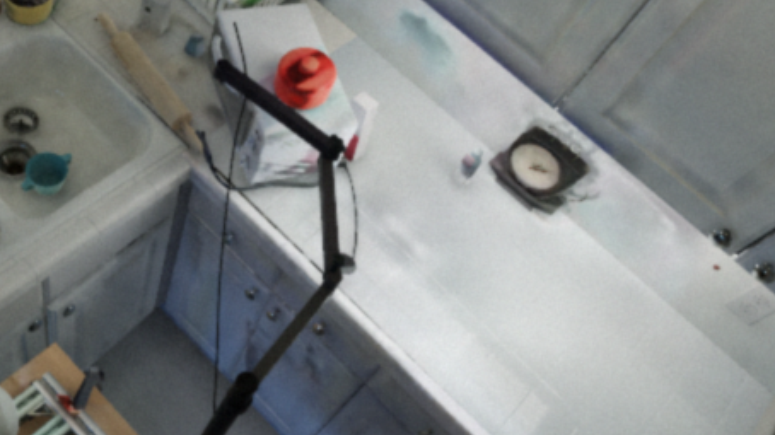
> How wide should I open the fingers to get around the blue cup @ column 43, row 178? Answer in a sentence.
The real width of the blue cup @ column 43, row 178 is roughly 0.10 m.
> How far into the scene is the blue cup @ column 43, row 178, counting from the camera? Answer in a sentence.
In this image, the depth of the blue cup @ column 43, row 178 is roughly 1.90 m.
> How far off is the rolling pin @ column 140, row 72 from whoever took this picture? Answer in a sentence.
The rolling pin @ column 140, row 72 sits 1.82 m from the camera.
